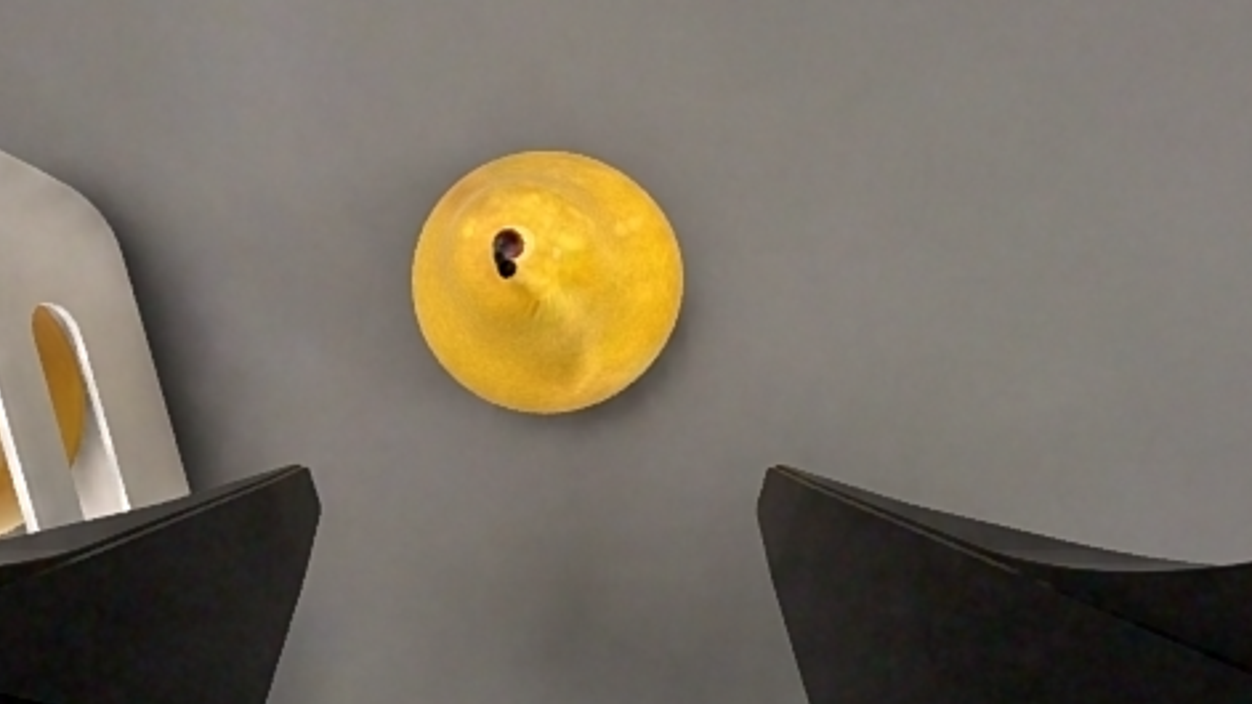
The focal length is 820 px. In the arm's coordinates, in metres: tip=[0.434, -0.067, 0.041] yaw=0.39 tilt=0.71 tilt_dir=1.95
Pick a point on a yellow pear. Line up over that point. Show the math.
Yellow pear: pixel (519, 237)
Going straight down, the gripper lands at: (538, 409)
Gap right in the picture ~ -0.004 m
Gap up in the picture ~ 0.046 m
Picture right, in the arm's axes = (cos(yaw), sin(yaw)) = (cos(0.39), sin(0.39)) = (0.925, 0.380)
Picture up, in the arm's axes = (-sin(yaw), cos(yaw)) = (-0.380, 0.925)
Move = gap right * picture right + gap up * picture up = -0.004 * (0.925, 0.380) + 0.046 * (-0.380, 0.925) = (-0.021, 0.041) m
Target = tip + move = (0.434, -0.067) + (-0.021, 0.041) = (0.413, -0.026) m
Distance to move = sqrt((-0.021)**2 + 0.041**2) = 0.046 m
Lined up before the move (within 0.02 m)? 0.046 >= 0.02, so no
